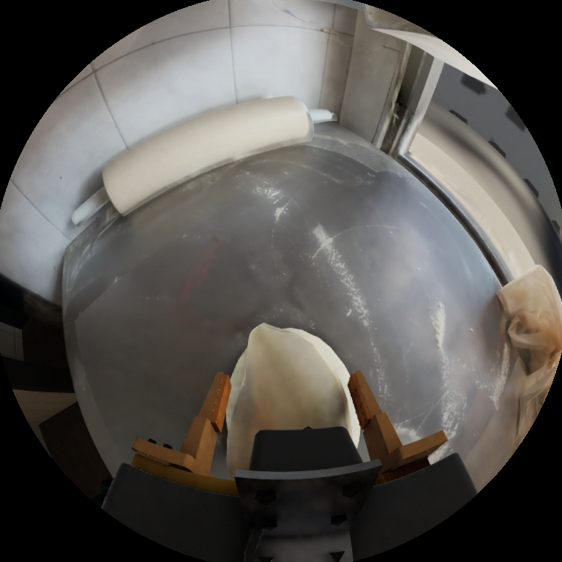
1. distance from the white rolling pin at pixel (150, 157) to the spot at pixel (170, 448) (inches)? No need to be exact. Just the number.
11
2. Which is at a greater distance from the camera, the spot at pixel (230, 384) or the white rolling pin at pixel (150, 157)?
white rolling pin at pixel (150, 157)
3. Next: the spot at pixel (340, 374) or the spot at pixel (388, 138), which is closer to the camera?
spot at pixel (340, 374)
